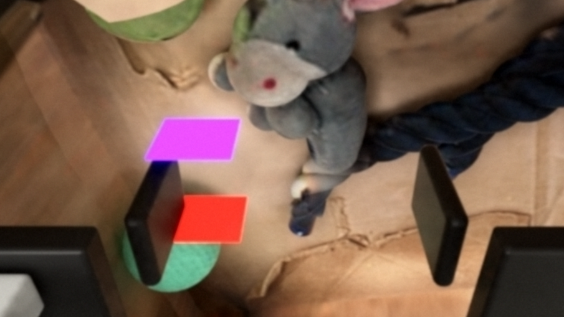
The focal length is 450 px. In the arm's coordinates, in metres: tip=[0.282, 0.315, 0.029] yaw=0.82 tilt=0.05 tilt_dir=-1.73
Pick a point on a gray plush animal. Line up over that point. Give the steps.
Gray plush animal: pixel (320, 91)
Where the gripper would land: (307, 79)
Error right in the image ~ 0.005 m
Error up in the image ~ -0.006 m
Image right, in the arm's axes = (cos(yaw), sin(yaw)) = (cos(0.82), sin(0.82)) = (0.682, 0.731)
Image up, in the arm's axes = (-sin(yaw), cos(yaw)) = (-0.731, 0.682)
Move = error right * image right + error up * image up = 0.005 * (0.682, 0.731) + (-0.006) * (-0.731, 0.682) = (0.008, 0.000) m
Target = tip + move = (0.282, 0.315) + (0.008, 0.000) = (0.290, 0.315) m
Length of the move = sqrt(0.008**2 + 0.000**2) = 0.008 m
Lined up to begin with (within 0.02 m)? 0.008 < 0.02, so yes
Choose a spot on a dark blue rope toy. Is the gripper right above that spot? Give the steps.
Dark blue rope toy: pixel (530, 91)
Where the gripper would land: (307, 79)
Error right in the image ~ 0.079 m
Error up in the image ~ -0.007 m
Image right, in the arm's axes = (cos(yaw), sin(yaw)) = (cos(0.82), sin(0.82)) = (0.682, 0.731)
Image up, in the arm's axes = (-sin(yaw), cos(yaw)) = (-0.731, 0.682)
Move = error right * image right + error up * image up = 0.079 * (0.682, 0.731) + (-0.007) * (-0.731, 0.682) = (0.059, 0.053) m
Target = tip + move = (0.282, 0.315) + (0.059, 0.053) = (0.341, 0.368) m
Length of the move = sqrt(0.059**2 + 0.053**2) = 0.079 m
Lined up (within 0.02 m)? 0.079 >= 0.02, so no
